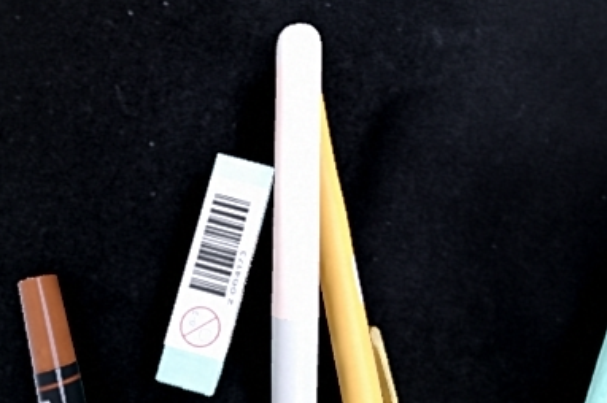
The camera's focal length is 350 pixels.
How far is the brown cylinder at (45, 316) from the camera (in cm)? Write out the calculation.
Real size ≈ 2.5 cm
Endpoints: (37, 276), (55, 367)
Size in the image = √((55 − 37)² + (367 − 276)²) = 93 px
Distance = focal length × real size / size in the image = 350 × 2.5 / 93 = 9.4 cm
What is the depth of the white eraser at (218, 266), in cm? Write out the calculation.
Real size ≈ 5.9 cm
Endpoints: (184, 388), (247, 162)
Size in the image = √((247 − 184)² + (388 − 162)²) = 235 px
Distance = focal length × real size / size in the image = 350 × 5.9 / 235 = 8.8 cm
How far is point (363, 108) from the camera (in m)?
0.106
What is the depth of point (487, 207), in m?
0.103
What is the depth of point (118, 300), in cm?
10.3
